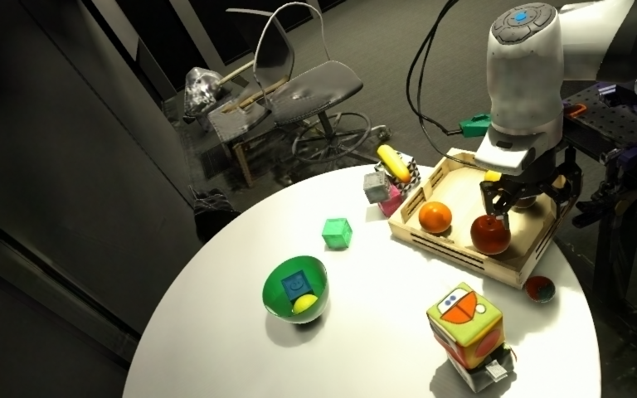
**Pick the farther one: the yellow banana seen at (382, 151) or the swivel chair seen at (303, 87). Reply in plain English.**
Looking at the yellow banana seen at (382, 151) and the swivel chair seen at (303, 87), the one further back is the swivel chair.

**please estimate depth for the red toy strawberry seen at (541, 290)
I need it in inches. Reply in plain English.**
The range from the camera to the red toy strawberry seen at (541, 290) is 25.9 in.

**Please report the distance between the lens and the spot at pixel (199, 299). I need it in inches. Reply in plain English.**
The camera is separated from the spot at pixel (199, 299) by 40.0 in.

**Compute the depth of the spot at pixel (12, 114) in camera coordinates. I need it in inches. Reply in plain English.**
The spot at pixel (12, 114) appears at a camera distance of 45.2 in.

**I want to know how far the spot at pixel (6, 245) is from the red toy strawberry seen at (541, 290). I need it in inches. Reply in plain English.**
Taking depth into account, the spot at pixel (6, 245) and the red toy strawberry seen at (541, 290) are 43.4 in apart.

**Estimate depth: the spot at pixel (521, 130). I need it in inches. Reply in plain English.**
The depth of the spot at pixel (521, 130) is 20.1 in.

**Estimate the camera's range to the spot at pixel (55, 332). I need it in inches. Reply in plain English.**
Seen from the camera, the spot at pixel (55, 332) lies at a depth of 35.0 in.

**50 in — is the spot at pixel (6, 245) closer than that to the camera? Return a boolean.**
True

